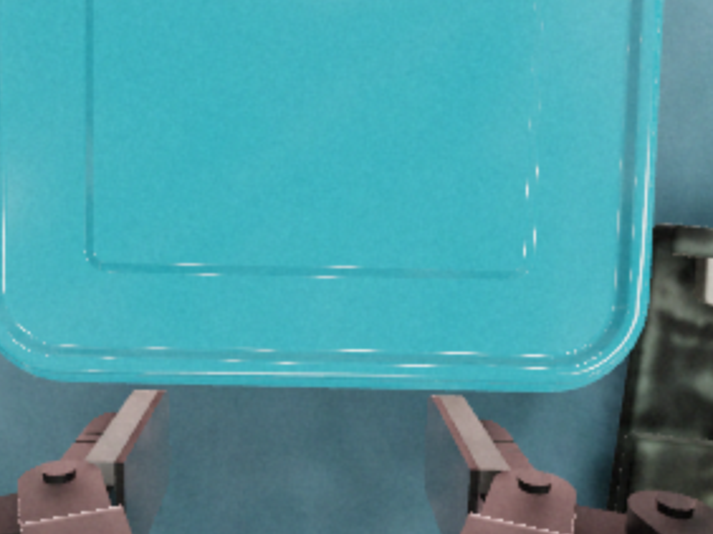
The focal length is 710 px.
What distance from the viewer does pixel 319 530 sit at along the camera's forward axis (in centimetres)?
18.8

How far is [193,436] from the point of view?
18.3 centimetres

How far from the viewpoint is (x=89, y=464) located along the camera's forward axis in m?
0.109

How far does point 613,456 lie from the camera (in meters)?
0.190

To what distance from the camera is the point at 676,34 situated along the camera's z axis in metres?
0.181

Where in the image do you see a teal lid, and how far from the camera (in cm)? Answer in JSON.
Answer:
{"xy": [453, 107], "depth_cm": 14.5}

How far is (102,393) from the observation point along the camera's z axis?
7.11 inches
